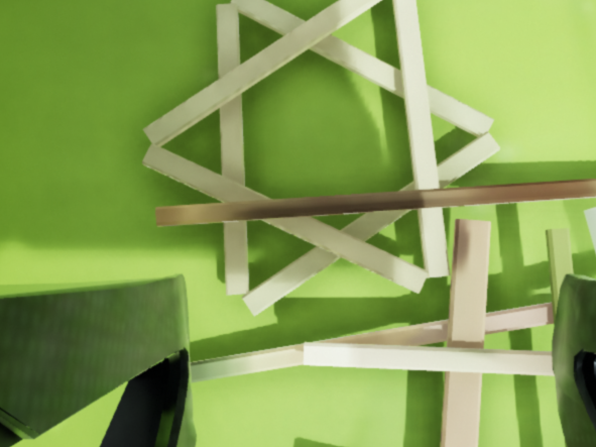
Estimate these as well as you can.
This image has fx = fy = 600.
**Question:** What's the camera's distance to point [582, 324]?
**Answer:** approx. 7.4 centimeters

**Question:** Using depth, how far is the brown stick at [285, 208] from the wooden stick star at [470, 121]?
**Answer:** approx. 4.5 centimeters

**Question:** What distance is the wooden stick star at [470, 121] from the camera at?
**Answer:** approx. 12.9 centimeters

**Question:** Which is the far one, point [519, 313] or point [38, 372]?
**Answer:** point [519, 313]

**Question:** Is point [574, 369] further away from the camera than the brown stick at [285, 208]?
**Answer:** no

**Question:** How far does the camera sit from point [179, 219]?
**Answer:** approx. 11.8 centimeters

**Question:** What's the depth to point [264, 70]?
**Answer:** approx. 12.7 centimeters

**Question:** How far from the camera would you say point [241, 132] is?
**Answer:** approx. 12.9 centimeters

